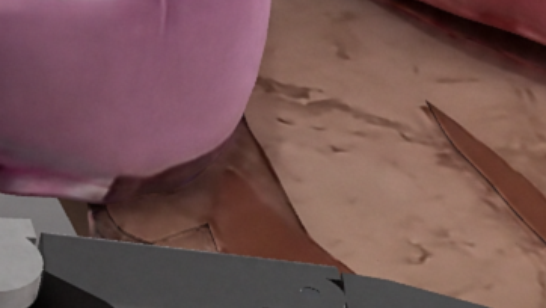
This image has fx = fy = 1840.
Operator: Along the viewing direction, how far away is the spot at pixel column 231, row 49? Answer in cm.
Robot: 65.2
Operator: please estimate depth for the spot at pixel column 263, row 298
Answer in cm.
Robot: 52.3
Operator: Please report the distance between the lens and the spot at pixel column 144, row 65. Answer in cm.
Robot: 61.7
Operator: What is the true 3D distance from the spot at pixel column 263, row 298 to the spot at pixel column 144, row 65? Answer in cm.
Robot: 12.4
